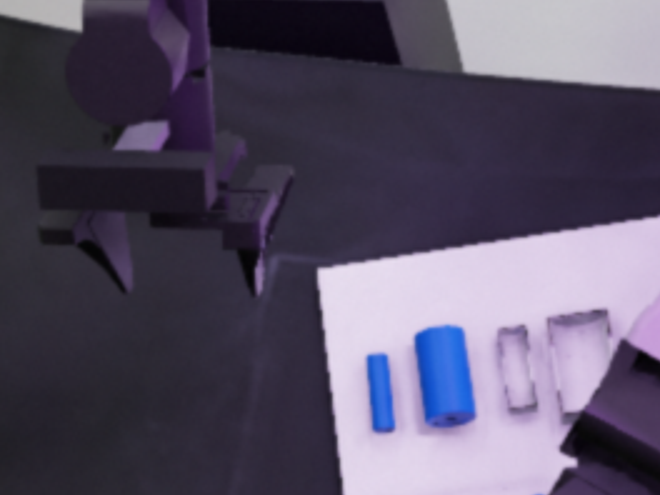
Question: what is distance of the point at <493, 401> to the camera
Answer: 199 centimetres

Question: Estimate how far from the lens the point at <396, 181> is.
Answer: 206 centimetres

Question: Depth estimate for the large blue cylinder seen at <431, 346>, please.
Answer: 198 centimetres

